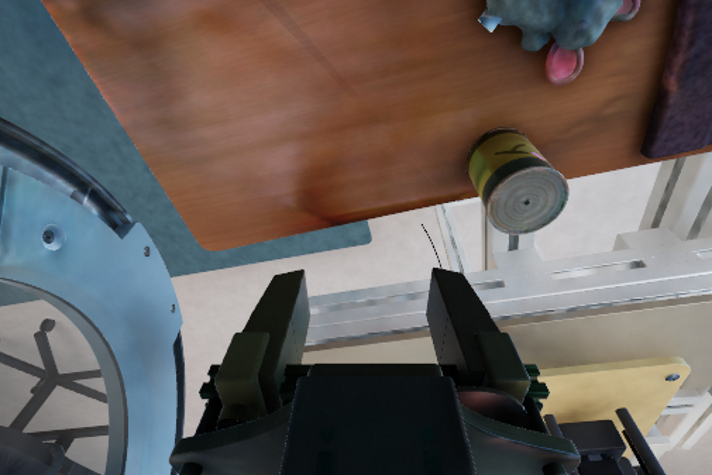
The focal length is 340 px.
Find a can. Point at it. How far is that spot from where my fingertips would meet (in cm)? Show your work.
Where the fingertips would meet: at (368, 293), depth ≈ 13.9 cm
Can: at (506, 171), depth ≈ 18.1 cm
Forward = object depth − fingertip depth = 18.1 − 13.9 = 4.2 cm
Right of the fingertips ≈ 7.4 cm
Down from the fingertips ≈ -6.0 cm
Straight-line distance = √(forward² + right² + down²) = √(4.2² + 7.4² + (-6.0)²) = 10.4 cm
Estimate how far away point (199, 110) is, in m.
0.213
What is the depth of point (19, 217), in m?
0.094
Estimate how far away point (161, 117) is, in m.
0.216
